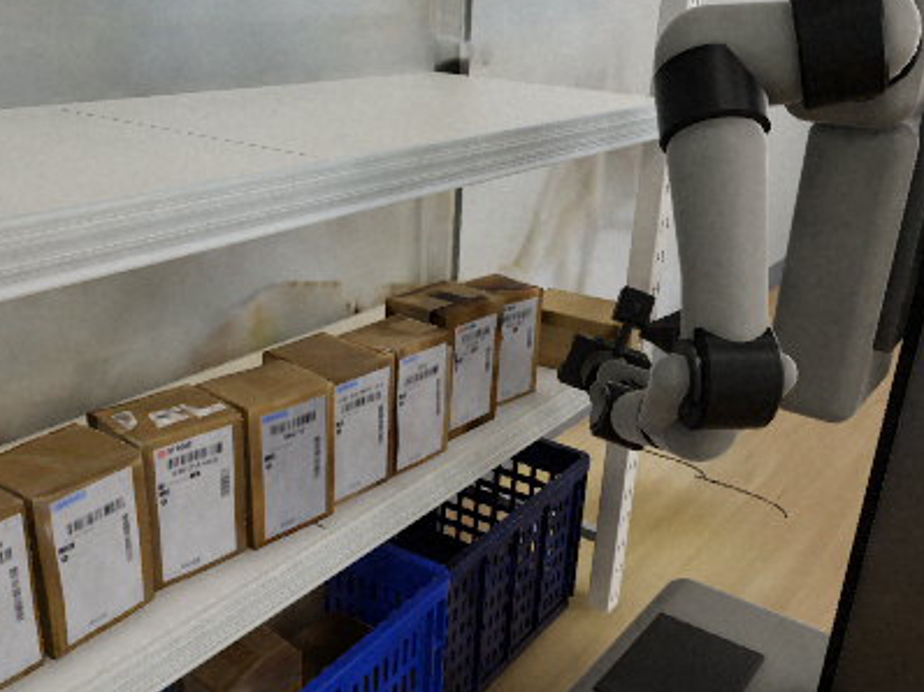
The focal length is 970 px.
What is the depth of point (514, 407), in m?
1.241
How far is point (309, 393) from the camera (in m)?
0.901
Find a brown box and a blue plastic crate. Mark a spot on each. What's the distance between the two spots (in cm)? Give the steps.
Brown box: at (75, 525), depth ≈ 73.8 cm
Blue plastic crate: at (432, 581), depth ≈ 116.5 cm
Difference across the image ≈ 29.4 cm
Depth difference = 116.5 − 73.8 = 42.7 cm
Straight-line distance = √(difference across the image² + depth difference²) = √(29.4² + 42.7²) = 51.8 cm
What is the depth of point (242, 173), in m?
0.743
